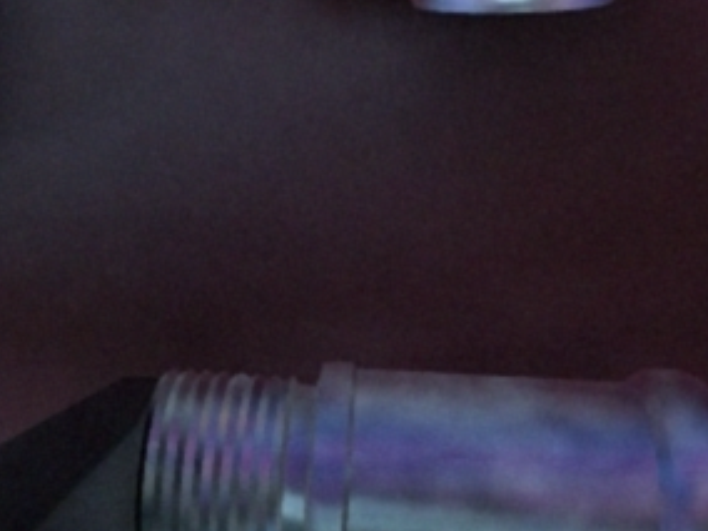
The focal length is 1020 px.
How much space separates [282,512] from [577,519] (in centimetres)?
2.6

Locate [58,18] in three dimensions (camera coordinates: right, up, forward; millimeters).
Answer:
(-40, 33, 134)

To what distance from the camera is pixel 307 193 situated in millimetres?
144

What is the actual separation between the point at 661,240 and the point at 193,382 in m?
0.08

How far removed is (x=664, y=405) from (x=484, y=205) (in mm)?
55

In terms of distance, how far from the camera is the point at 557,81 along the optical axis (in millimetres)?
139

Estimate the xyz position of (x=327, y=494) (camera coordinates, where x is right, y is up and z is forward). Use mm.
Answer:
(-2, -20, 92)

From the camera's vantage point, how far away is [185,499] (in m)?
0.10

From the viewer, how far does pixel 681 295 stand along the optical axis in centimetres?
15.1

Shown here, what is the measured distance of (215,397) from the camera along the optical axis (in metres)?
0.10

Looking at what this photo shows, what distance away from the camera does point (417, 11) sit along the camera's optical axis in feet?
0.44

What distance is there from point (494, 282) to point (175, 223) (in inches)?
1.85

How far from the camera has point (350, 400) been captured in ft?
0.32

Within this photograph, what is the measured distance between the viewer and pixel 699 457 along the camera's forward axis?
0.09 m
